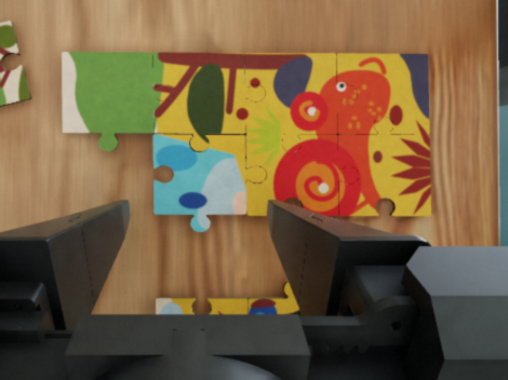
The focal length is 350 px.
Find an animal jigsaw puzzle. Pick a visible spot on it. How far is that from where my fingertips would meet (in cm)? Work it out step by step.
Where the fingertips would meet: pixel (198, 206), depth ~ 17.5 cm
Animal jigsaw puzzle: pixel (311, 119), depth ~ 22.0 cm
Ahead = object depth - fingertip depth = 22.0 - 17.5 = 4.5 cm
Right of the fingertips ~ 7.1 cm
Down from the fingertips ~ -4.9 cm
Total distance = sqrt(ahead**2 + right**2 + down**2) = sqrt(4.5**2 + 7.1**2 + (-4.9)**2) = 9.7 cm
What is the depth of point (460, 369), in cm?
7.6
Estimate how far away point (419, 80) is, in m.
0.220
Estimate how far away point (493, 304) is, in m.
0.078
